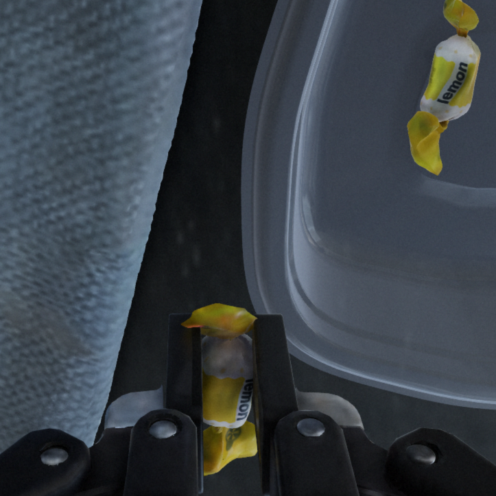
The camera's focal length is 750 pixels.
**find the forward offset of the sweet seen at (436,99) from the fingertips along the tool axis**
about 3.5 in

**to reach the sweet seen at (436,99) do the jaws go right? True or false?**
true

